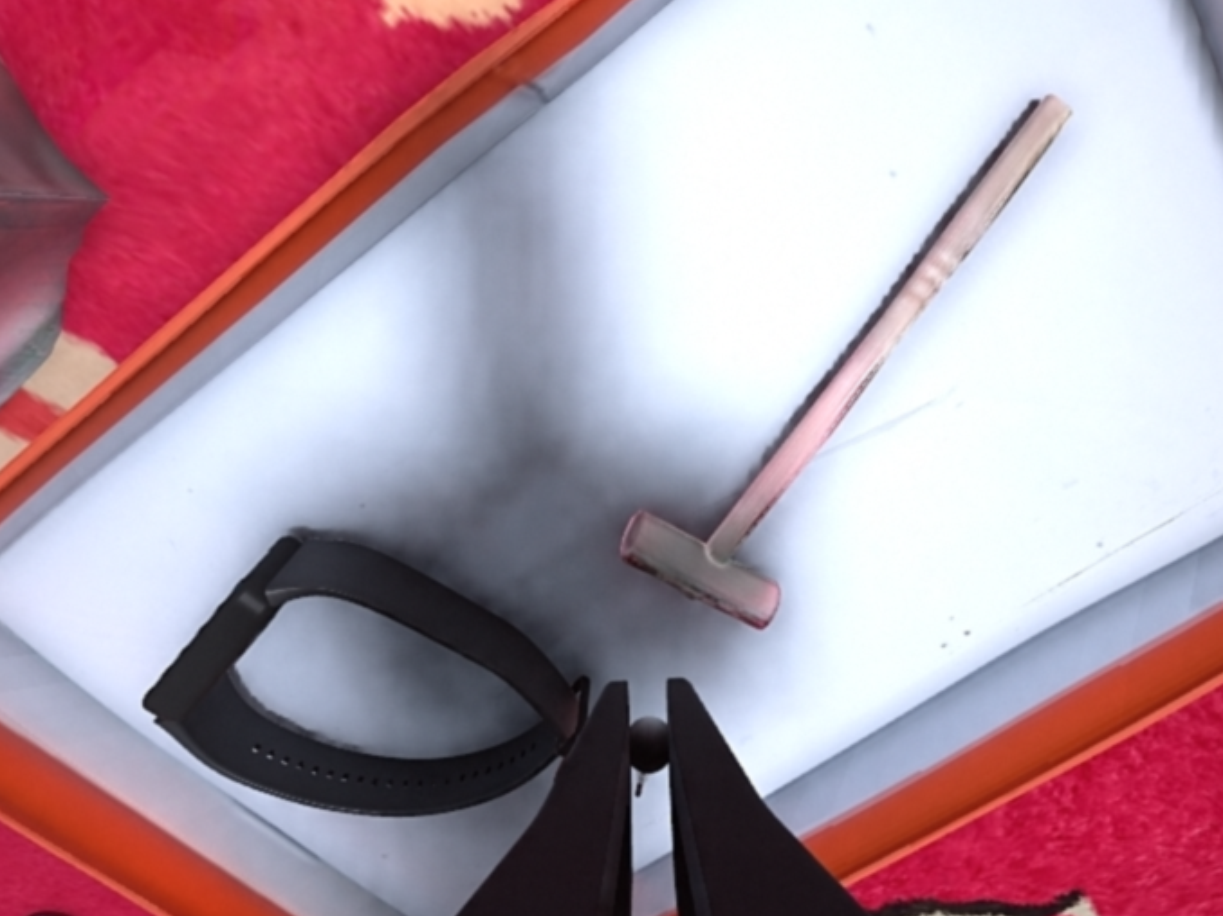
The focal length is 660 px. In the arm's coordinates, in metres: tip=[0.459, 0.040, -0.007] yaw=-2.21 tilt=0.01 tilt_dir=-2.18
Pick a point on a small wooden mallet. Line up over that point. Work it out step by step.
Small wooden mallet: at (653, 543)
Spot straight below the gripper: (641, 524)
Offset right in the image ≈ 0.003 m
Offset up in the image ≈ -0.004 m
Image right, in the arm's axes = (cos(yaw), sin(yaw)) = (cos(-2.21), sin(-2.21)) = (-0.597, -0.803)
Image up, in the arm's axes = (-sin(yaw), cos(yaw)) = (0.803, -0.597)
Move = offset right * image right + offset up * image up = 0.003 * (-0.597, -0.803) + (-0.004) * (0.803, -0.597) = (-0.005, 0.000) m
Goal = tip + move = (0.459, 0.040) + (-0.005, 0.000) = (0.454, 0.040) m
Length of the move = sqrt((-0.005)^2 + 0.000^2) = 0.005 m
Lined up already (within 0.02 m)? 0.005 < 0.02, so yes
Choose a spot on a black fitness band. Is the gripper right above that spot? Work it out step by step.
Black fitness band: at (404, 595)
Spot straight below the gripper: (641, 524)
Offset right in the image ≈ -0.053 m
Offset up in the image ≈ -0.012 m
Image right, in the arm's axes = (cos(yaw), sin(yaw)) = (cos(-2.21), sin(-2.21)) = (-0.597, -0.803)
Image up, in the arm's axes = (-sin(yaw), cos(yaw)) = (0.803, -0.597)
Move = offset right * image right + offset up * image up = -0.053 * (-0.597, -0.803) + (-0.012) * (0.803, -0.597) = (0.022, 0.050) m
Goal = tip + move = (0.459, 0.040) + (0.022, 0.050) = (0.481, 0.090) m
Length of the move = sqrt(0.022^2 + 0.050^2) = 0.055 m
Lined up (within 0.02 m)? 0.055 >= 0.02, so no
